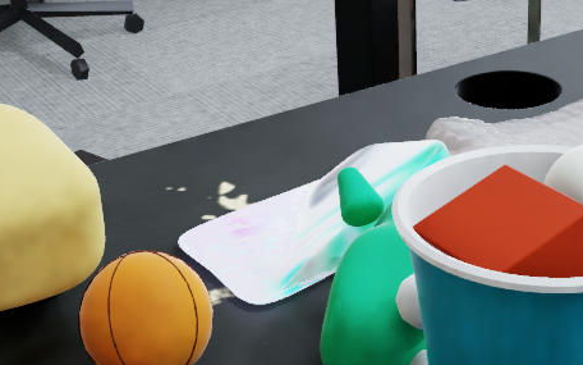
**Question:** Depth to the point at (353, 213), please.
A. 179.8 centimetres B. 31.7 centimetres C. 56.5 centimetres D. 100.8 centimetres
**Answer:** C. 56.5 centimetres

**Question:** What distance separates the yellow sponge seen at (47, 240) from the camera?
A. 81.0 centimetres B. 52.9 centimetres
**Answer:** B. 52.9 centimetres

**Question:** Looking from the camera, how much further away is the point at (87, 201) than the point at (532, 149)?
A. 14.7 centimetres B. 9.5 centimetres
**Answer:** B. 9.5 centimetres

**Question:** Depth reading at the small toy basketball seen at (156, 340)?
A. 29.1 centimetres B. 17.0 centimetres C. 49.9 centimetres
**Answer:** C. 49.9 centimetres

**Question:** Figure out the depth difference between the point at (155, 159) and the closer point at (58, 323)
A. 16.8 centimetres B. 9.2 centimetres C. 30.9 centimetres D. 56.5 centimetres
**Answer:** A. 16.8 centimetres

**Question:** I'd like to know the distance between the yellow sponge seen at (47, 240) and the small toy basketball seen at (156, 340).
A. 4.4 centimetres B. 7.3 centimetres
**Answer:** B. 7.3 centimetres

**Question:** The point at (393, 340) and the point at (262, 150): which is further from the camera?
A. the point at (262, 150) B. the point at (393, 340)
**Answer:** A. the point at (262, 150)

